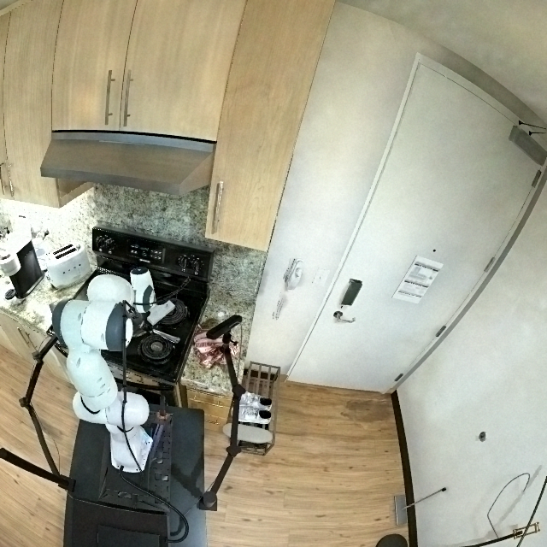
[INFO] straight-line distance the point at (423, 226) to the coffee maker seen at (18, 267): 2275 mm
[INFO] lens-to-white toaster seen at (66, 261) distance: 1275 mm
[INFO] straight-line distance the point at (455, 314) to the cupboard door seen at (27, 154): 2700 mm
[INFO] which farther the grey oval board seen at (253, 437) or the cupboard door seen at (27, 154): the grey oval board
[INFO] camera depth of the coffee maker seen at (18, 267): 1071 mm
